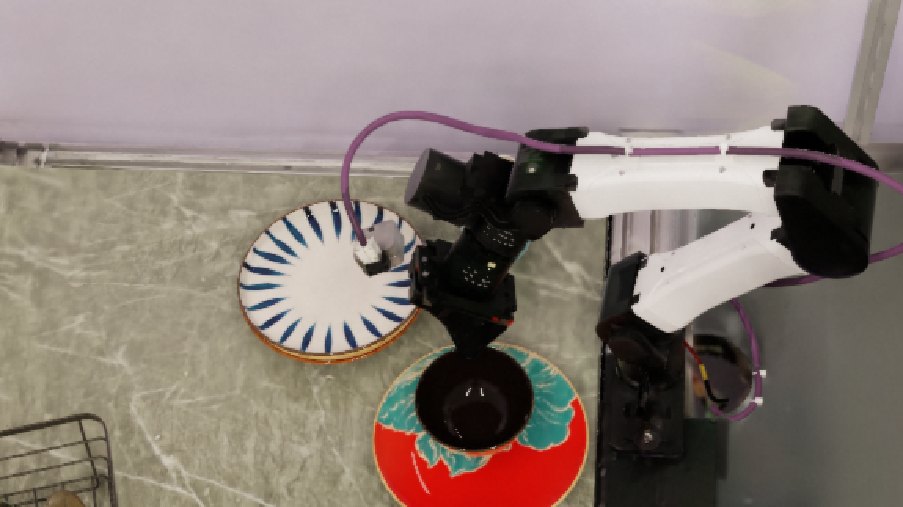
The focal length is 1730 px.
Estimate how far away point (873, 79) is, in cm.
179.0
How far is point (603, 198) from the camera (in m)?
1.474
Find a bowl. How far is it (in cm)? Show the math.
Position in the image: (468, 418)
Edges: (414, 401), (533, 401)
Apparent span = 533 - 414 = 119 px
Actual span ~ 11.6 cm
Depth = focal length * actual span / apparent span = 1730 * 11.6 / 119 = 168.6 cm
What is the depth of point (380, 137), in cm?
199.8
